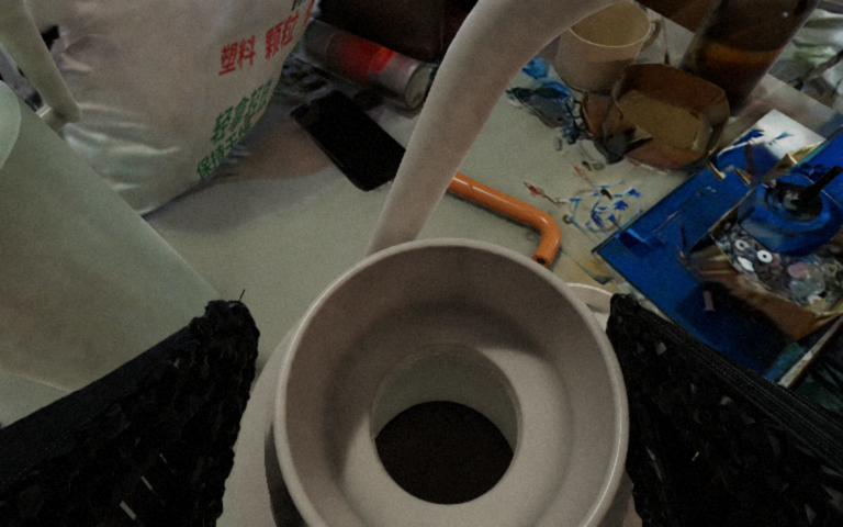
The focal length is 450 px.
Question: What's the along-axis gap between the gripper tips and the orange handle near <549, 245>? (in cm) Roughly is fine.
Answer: approximately 32 centimeters

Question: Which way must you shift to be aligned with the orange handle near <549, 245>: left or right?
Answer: right

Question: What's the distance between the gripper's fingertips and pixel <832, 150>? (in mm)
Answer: approximately 404 millimeters

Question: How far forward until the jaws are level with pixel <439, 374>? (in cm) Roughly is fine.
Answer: approximately 15 centimeters

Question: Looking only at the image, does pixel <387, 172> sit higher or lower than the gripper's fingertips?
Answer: higher

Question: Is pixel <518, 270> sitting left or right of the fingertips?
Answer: right

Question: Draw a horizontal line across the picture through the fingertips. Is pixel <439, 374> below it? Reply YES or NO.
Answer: YES

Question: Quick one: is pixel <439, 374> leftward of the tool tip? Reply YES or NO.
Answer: NO

